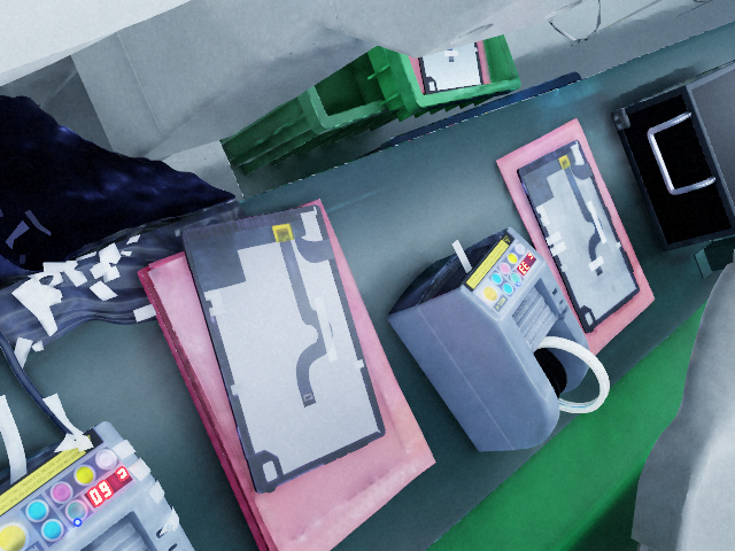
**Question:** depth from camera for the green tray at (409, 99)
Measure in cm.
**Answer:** 142.8 cm.

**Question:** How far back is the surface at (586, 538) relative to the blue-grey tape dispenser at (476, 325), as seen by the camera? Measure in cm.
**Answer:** 22.0 cm.

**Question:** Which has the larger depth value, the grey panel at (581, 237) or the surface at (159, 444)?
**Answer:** The grey panel at (581, 237).

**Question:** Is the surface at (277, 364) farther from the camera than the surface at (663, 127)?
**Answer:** No.

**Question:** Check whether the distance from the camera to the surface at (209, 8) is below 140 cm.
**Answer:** Yes.

